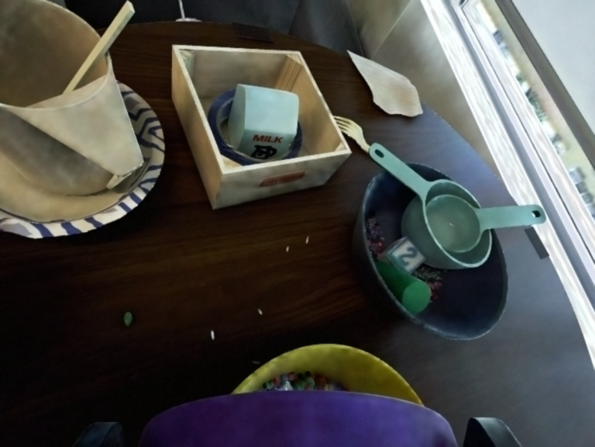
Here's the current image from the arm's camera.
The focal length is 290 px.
Hey, is the teal utensil @ x=411, y=227 within 60 centimeters of your fingertips right now? Write 1 for yes and 0 for no. 1
Is the wooden box @ x=198, y=74 leftwards compared to the claw? Write 1 for yes and 0 for no. 1
How far would my fingertips travel in a straight line to get to the utensil @ x=101, y=46? 21.0 centimeters.
As seen by the hand camera, should the hand move up or down to line up on the wooden box @ x=198, y=74? Up.
After going 45 centimeters forward, am I still short of the wooden box @ x=198, y=74? Write 1 for yes and 0 for no. 0
